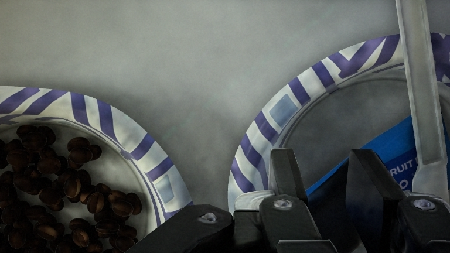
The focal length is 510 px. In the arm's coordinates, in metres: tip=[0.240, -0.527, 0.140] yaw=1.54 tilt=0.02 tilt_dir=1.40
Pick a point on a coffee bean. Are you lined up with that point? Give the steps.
Coffee bean: at (53, 231)
Where the gripper would land: (291, 121)
Error right in the picture: about -0.113 m
Error up in the picture: about -0.060 m
Picture right, in the arm's axes = (cos(yaw), sin(yaw)) = (cos(1.54), sin(1.54)) = (0.031, 1.000)
Picture up, in the arm's axes = (-sin(yaw), cos(yaw)) = (-1.000, 0.031)
Move = error right * picture right + error up * picture up = -0.113 * (0.031, 1.000) + (-0.060) * (-1.000, 0.031) = (0.056, -0.115) m
New position = tip + move = (0.240, -0.527) + (0.056, -0.115) = (0.296, -0.642) m
Distance to move = sqrt(0.056^2 + (-0.115)^2) = 0.128 m
Lined up (within 0.02 m)? 0.128 >= 0.02, so no
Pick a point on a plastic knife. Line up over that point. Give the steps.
Plastic knife: at (428, 119)
Where the gripper would land: (291, 121)
Error right in the picture: about 0.055 m
Error up in the picture: about 0.005 m
Picture right, in the arm's axes = (cos(yaw), sin(yaw)) = (cos(1.54), sin(1.54)) = (0.031, 1.000)
Picture up, in the arm's axes = (-sin(yaw), cos(yaw)) = (-1.000, 0.031)
Move = error right * picture right + error up * picture up = 0.055 * (0.031, 1.000) + 0.005 * (-1.000, 0.031) = (-0.003, 0.055) m
New position = tip + move = (0.240, -0.527) + (-0.003, 0.055) = (0.237, -0.472) m
Distance to move = sqrt((-0.003)^2 + 0.055^2) = 0.055 m
Already lined up (within 0.02 m)? 0.055 >= 0.02, so no
